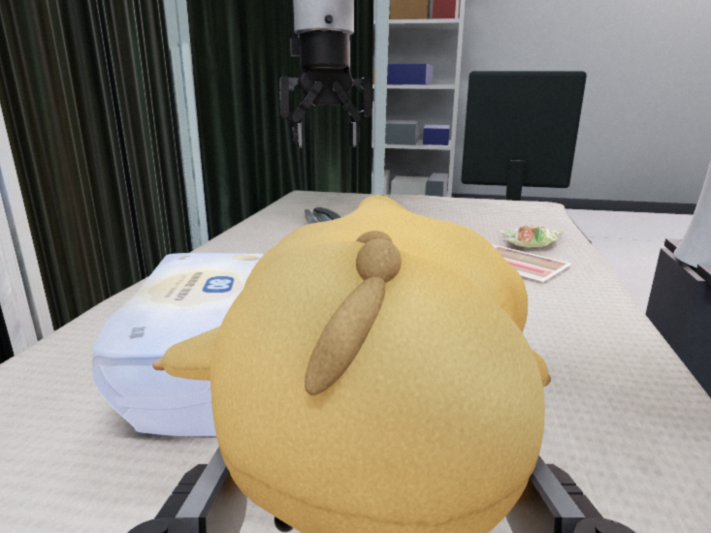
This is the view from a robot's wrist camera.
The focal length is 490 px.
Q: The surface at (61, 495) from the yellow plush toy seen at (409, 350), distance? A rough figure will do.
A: 30 centimetres
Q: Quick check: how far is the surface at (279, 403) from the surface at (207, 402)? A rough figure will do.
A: 25 centimetres
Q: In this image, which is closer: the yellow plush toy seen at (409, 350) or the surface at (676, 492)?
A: the yellow plush toy seen at (409, 350)
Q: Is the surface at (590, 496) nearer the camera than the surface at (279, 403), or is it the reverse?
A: the surface at (279, 403)
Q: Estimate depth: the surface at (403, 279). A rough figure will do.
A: 12 centimetres
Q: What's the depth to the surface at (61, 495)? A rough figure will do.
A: 31 centimetres
